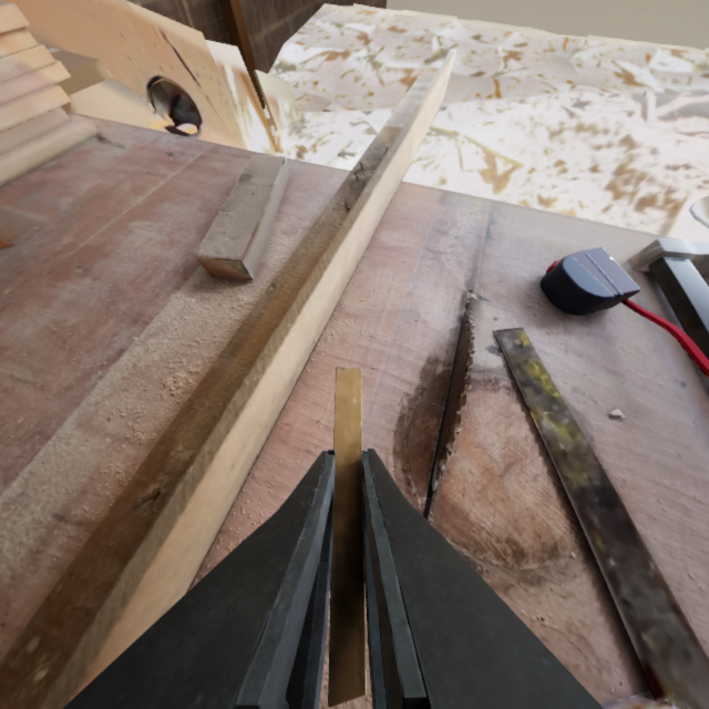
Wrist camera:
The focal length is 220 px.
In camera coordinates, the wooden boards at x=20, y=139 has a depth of 14 inches.
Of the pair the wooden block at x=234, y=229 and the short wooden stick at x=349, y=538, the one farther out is the wooden block.
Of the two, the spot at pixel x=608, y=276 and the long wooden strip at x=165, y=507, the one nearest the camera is the long wooden strip at x=165, y=507.
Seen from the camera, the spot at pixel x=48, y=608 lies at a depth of 5 inches.
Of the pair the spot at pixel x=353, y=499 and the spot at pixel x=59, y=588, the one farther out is the spot at pixel x=59, y=588.
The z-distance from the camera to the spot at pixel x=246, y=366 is 8 inches.
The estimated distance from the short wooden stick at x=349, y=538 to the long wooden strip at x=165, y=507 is 4 inches.
